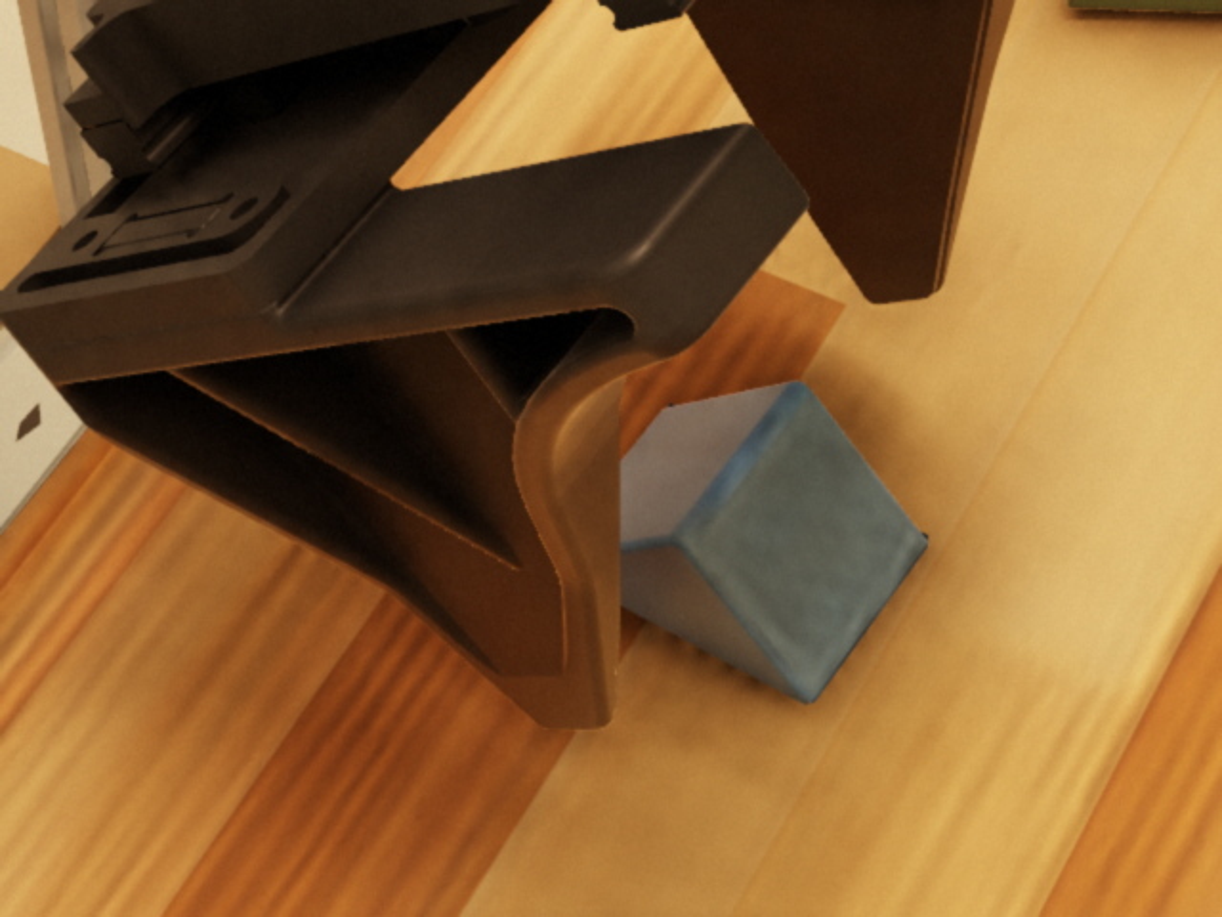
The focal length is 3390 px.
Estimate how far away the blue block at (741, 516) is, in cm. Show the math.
Real span ≈ 3.9 cm
Endpoints: (637, 440), (877, 614)
Span in pixels = √((877 - 637)² + (614 - 440)²) = 296 px
Depth = focal length · real span / span in pixels = 3390 · 3.9 / 296 = 44.7 cm
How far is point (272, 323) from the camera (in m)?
0.322
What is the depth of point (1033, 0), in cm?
48.7
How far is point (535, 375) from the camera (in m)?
0.322
